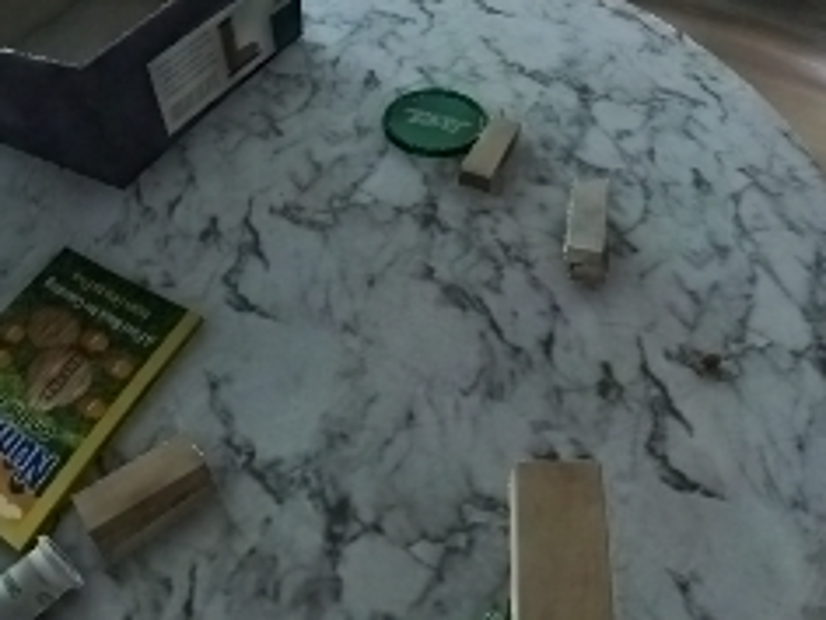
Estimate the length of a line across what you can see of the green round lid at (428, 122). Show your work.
True size ~ 8.6 cm
Endpoints: (382, 122), (486, 122)
Size in pixels = 486 - 382 = 104 px
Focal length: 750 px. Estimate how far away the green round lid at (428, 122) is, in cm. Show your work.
Depth = focal length * true size / size in pixels = 750 * 8.6 / 104 = 62.0 cm
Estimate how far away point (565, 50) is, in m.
0.70
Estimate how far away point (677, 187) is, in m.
0.57
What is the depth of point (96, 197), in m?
0.56
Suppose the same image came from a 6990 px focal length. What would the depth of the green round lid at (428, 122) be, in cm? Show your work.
Depth = focal length * true size / size in pixels = 6990 * 8.6 / 104 = 578.0 cm
